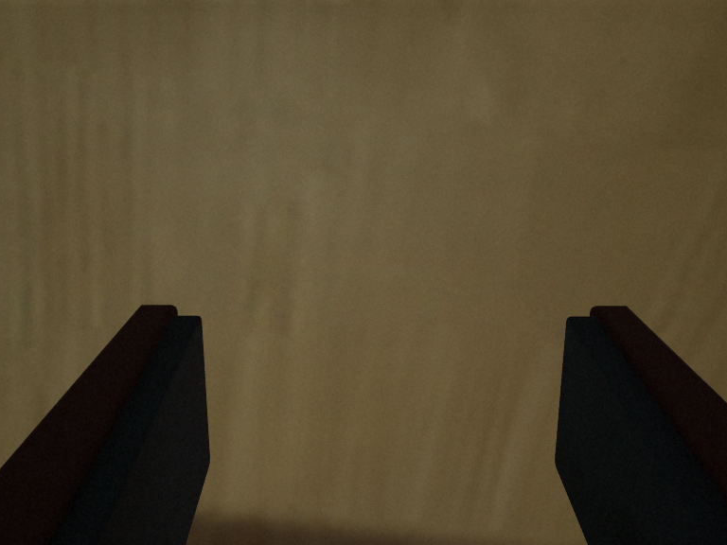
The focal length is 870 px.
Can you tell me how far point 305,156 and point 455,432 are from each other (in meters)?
0.113

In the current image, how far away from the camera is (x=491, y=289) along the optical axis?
0.946 ft

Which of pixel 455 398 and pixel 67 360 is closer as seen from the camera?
pixel 67 360

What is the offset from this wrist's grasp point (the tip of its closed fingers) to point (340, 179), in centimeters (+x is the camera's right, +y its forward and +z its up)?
(-0.9, 16.6, 4.2)

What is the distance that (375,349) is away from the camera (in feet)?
0.957

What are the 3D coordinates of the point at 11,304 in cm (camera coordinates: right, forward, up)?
(-11.0, 27.1, -1.0)

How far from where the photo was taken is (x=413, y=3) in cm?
25.2

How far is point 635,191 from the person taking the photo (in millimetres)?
281

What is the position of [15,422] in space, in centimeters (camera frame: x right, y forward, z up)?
(-11.4, 28.6, -4.9)

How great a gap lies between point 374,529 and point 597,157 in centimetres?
15.4

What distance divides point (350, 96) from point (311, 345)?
8.3cm

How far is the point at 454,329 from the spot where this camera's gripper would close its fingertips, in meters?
0.192

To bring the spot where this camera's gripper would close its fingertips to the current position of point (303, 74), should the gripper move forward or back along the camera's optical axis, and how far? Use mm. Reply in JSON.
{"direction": "forward", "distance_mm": 153}

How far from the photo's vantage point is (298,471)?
306mm

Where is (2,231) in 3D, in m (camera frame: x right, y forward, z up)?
(-0.109, 0.262, 0.012)

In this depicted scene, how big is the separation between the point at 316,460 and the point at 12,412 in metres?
0.102

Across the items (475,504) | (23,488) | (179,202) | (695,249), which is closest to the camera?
(23,488)

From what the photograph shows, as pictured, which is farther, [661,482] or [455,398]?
[455,398]

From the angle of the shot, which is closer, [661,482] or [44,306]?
[661,482]

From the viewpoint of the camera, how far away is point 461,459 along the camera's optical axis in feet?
1.023

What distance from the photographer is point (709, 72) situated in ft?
0.885

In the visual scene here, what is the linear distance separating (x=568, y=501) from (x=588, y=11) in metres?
0.175

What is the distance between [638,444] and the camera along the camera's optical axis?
7.4cm

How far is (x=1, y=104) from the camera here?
0.249m

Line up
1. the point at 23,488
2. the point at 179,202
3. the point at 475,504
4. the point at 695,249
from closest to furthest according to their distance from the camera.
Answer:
the point at 23,488, the point at 179,202, the point at 695,249, the point at 475,504

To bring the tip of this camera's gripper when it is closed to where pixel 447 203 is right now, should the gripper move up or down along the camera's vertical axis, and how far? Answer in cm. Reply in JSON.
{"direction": "up", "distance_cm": 3.5}

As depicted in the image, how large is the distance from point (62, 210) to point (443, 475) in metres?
0.159
